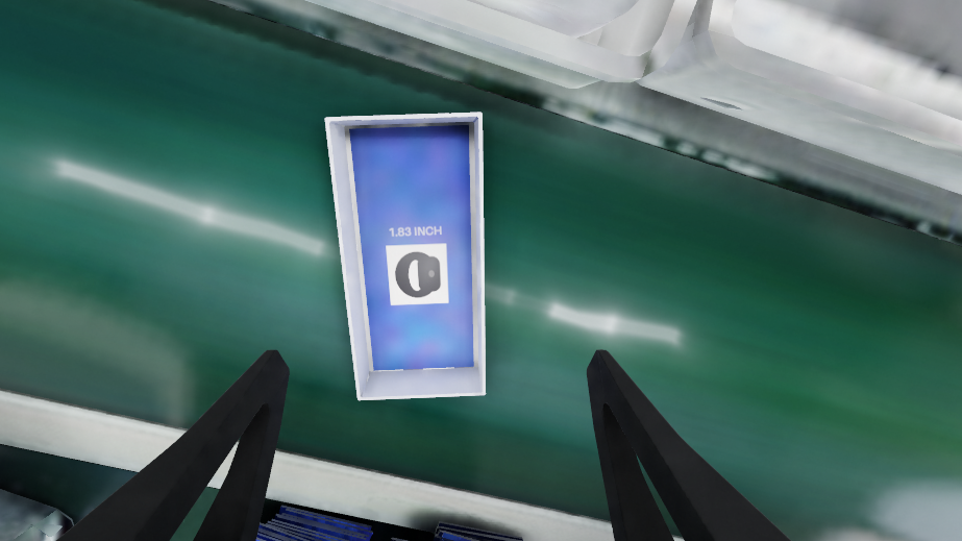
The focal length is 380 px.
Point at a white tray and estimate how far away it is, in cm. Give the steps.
Position in the image: (471, 387)
Edges: (403, 114), (412, 398)
Apparent span = sqrt((412 - 403)^2 + (398 - 114)^2) = 284 px
Physical span ≈ 15.0 cm
Depth = focal length * physical span / apparent span = 380 * 15.0 / 284 = 20.1 cm
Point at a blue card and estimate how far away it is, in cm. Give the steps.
Position in the image: (414, 248)
Edges: (409, 127), (416, 368)
Apparent span = sqrt((416 - 409)^2 + (368 - 127)^2) = 241 px
Physical span ≈ 13.6 cm
Depth = focal length * physical span / apparent span = 380 * 13.6 / 241 = 21.4 cm
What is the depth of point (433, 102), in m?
0.189
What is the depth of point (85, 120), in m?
0.188
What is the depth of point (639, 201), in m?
0.205
